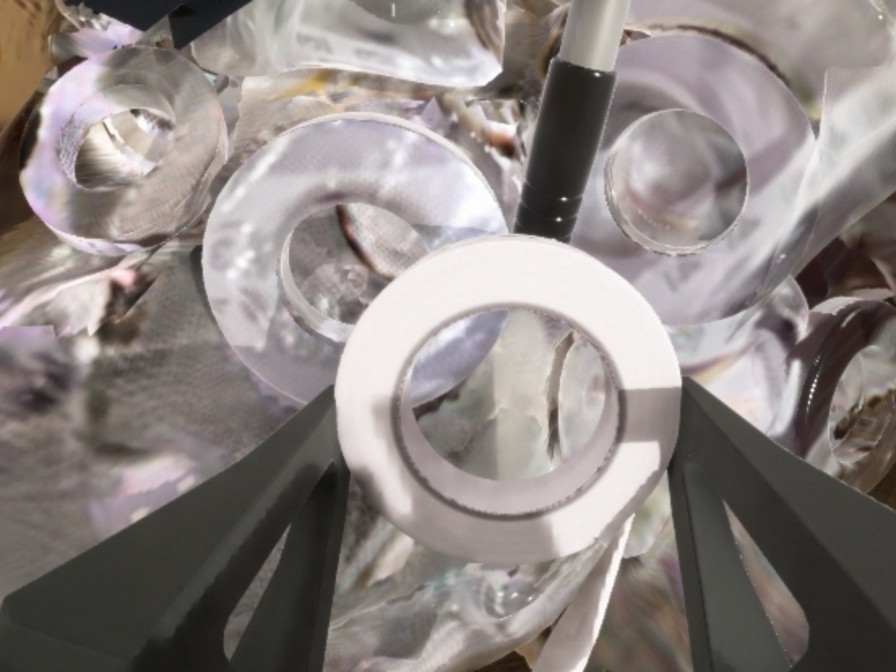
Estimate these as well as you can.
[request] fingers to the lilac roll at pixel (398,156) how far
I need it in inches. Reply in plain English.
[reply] The fingertips are 2.1 inches from the lilac roll at pixel (398,156).
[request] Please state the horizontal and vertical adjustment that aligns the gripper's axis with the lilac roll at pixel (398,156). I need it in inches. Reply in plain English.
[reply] To center the lilac roll at pixel (398,156) on the tool axis, the gripper moves 0.9 inches to the left and 1.5 inches up.
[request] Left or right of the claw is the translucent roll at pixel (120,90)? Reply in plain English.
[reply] Left, as far as I can tell.
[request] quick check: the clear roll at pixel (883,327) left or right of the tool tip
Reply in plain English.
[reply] Should be right.
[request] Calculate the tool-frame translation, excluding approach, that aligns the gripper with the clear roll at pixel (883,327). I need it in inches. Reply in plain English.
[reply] The alignment correction needed for the clear roll at pixel (883,327) in the gripper's frame is 4.3 inches to the right and 0.5 inches down.
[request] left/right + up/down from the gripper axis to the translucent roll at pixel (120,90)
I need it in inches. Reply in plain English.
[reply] To line the gripper up with the translucent roll at pixel (120,90) in its own frame, it should move 4.4 inches to the left and 1.7 inches up.
